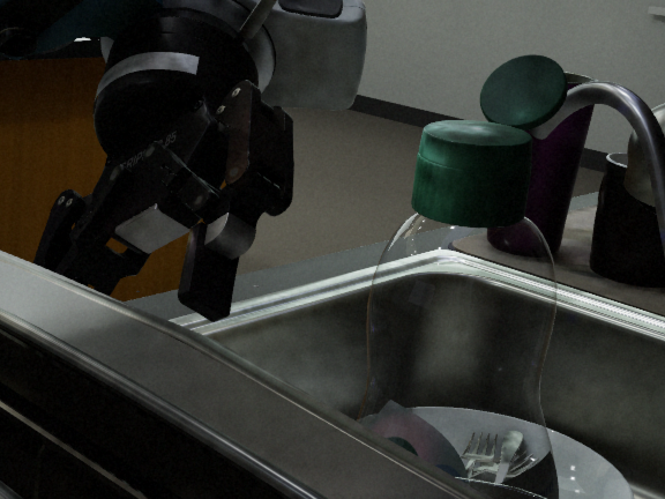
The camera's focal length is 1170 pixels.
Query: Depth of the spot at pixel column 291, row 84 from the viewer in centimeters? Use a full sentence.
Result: The image puts the spot at pixel column 291, row 84 at a depth of 59.3 cm.
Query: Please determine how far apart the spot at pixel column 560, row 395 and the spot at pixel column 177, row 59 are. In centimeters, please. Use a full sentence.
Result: The spot at pixel column 560, row 395 and the spot at pixel column 177, row 59 are 52.7 cm apart.
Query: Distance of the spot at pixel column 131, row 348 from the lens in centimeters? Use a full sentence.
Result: The image puts the spot at pixel column 131, row 348 at a depth of 19.6 cm.
